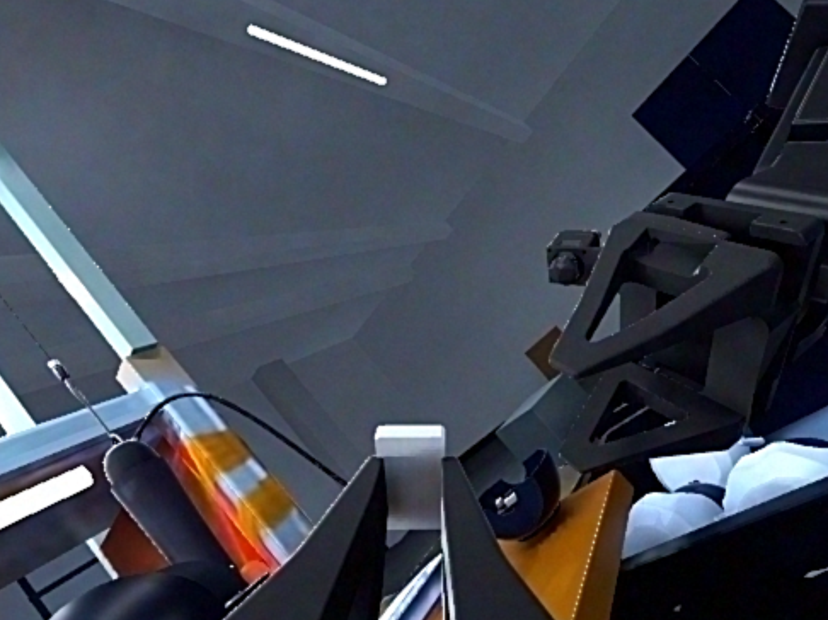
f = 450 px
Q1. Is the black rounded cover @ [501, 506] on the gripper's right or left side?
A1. right

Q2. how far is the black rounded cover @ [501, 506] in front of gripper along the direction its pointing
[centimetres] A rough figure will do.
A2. 21 cm

